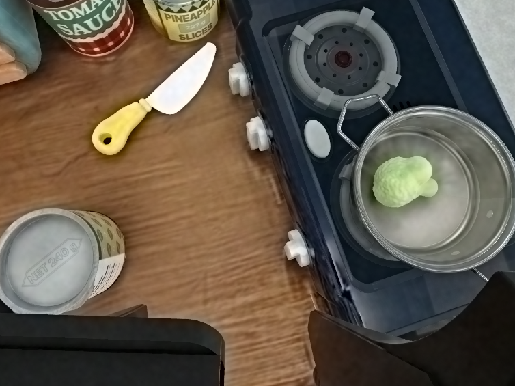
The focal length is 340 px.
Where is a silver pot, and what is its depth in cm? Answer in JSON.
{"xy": [483, 212], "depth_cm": 22.0}
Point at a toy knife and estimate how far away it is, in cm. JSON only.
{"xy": [164, 98], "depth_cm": 28.8}
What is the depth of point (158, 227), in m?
0.275
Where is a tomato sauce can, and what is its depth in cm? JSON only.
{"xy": [95, 27], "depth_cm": 26.3}
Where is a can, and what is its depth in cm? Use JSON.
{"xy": [106, 227], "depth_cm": 24.7}
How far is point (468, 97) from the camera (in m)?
0.255
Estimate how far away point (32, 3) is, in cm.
23.3
